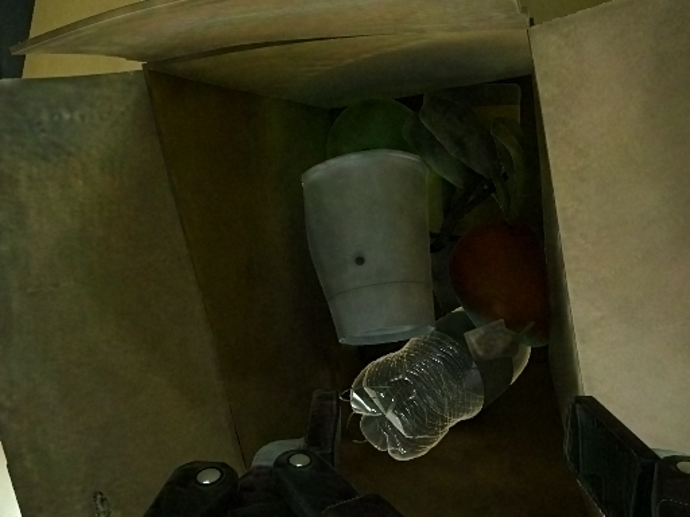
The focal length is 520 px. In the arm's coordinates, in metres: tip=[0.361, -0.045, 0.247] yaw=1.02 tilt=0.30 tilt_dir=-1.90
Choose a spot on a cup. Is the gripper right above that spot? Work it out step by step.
Cup: at (391, 218)
Where the gripper would land: (475, 281)
Error right in the picture ≈ -0.050 m
Error up in the picture ≈ 0.034 m
Picture right, in the arm's axes = (cos(yaw), sin(yaw)) = (cos(1.02), sin(1.02)) = (0.523, 0.852)
Picture up, in the arm's axes = (-sin(yaw), cos(yaw)) = (-0.852, 0.523)
Move = error right × picture right + error up × picture up = -0.050 × (0.523, 0.852) + 0.034 × (-0.852, 0.523) = (-0.055, -0.025) m
Goal = tip + move = (0.361, -0.045) + (-0.055, -0.025) = (0.306, -0.070) m
Distance to move = √((-0.055)² + (-0.025)²) = 0.060 m
Lined up (within 0.02 m)? 0.060 ≥ 0.02, so no
